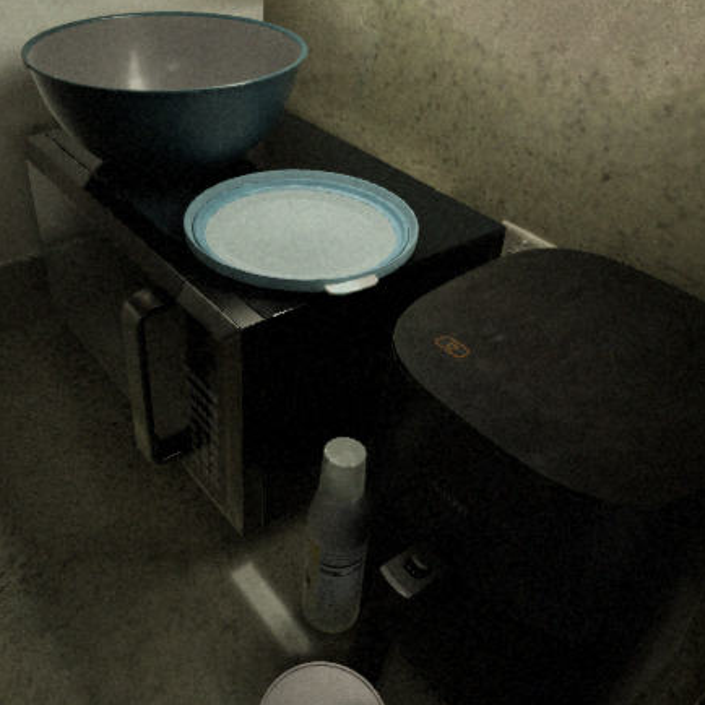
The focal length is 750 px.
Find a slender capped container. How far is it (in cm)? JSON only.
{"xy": [332, 536], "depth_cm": 61.2}
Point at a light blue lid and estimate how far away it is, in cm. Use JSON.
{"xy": [286, 252], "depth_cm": 69.8}
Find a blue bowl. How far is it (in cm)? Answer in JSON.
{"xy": [184, 99], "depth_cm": 69.4}
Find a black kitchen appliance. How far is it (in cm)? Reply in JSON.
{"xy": [445, 627], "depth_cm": 59.5}
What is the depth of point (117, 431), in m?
0.894
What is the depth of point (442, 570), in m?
0.563
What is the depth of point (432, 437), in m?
0.539
